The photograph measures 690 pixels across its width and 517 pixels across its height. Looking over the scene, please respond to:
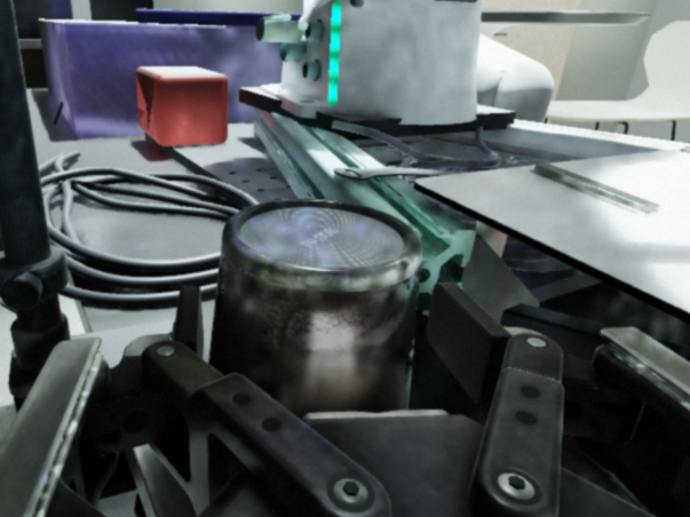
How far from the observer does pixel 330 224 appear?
0.15 meters

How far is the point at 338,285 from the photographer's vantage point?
0.12 meters

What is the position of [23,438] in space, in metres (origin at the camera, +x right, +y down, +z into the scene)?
(-0.054, 0.030, 0.075)

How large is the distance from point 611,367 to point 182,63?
0.55 m

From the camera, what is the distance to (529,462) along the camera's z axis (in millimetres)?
86

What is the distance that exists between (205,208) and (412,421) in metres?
0.27

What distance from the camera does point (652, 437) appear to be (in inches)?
5.11

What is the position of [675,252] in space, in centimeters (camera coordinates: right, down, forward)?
(11.0, -0.2, 19.7)

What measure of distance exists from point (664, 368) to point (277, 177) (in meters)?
0.32

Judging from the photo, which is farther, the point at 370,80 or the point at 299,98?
the point at 299,98

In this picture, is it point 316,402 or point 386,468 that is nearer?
point 386,468

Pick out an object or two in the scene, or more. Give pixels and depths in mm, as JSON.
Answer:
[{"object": "red box", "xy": [192, 94], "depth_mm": 461}, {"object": "chair", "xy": [572, 114], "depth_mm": 1908}, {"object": "cable coil", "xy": [173, 277], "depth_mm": 229}]

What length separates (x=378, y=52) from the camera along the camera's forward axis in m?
0.38

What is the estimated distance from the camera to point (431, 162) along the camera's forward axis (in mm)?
345

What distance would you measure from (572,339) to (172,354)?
0.471ft

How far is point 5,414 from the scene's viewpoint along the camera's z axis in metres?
1.27

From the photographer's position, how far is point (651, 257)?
189mm
